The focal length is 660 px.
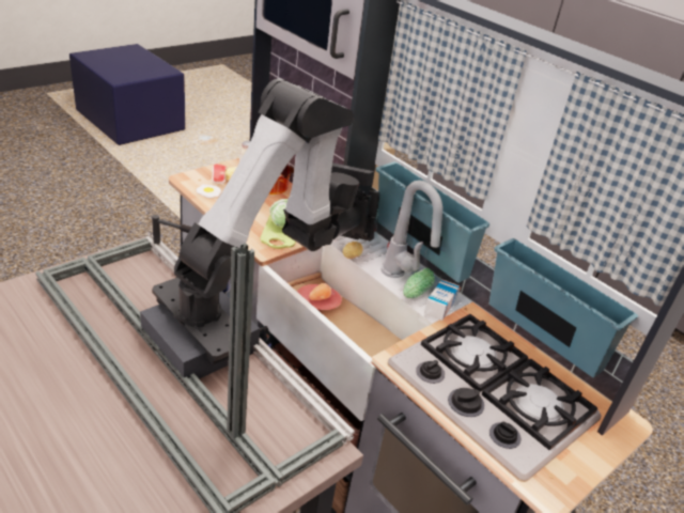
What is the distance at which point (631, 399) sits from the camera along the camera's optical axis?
1.05 m

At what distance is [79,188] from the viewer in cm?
243.4

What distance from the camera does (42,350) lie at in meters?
1.06

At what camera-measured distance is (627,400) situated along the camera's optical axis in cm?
103.9

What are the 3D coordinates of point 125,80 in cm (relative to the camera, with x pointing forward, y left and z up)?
(263.2, 86.1, 70.0)

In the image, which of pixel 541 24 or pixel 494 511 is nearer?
pixel 494 511

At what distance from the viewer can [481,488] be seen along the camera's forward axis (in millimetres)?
1018

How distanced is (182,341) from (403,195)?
1.670 ft

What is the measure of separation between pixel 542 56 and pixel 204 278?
2.052ft

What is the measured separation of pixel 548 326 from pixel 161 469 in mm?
657

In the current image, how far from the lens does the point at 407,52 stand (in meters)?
1.21

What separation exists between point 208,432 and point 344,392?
0.33m

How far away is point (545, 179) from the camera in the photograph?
106.4cm

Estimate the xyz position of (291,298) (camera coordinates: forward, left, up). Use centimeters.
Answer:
(127.3, 9.8, -8.1)

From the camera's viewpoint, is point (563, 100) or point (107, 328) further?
point (107, 328)

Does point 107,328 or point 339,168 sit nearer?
point 107,328

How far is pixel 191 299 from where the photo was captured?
3.349 feet
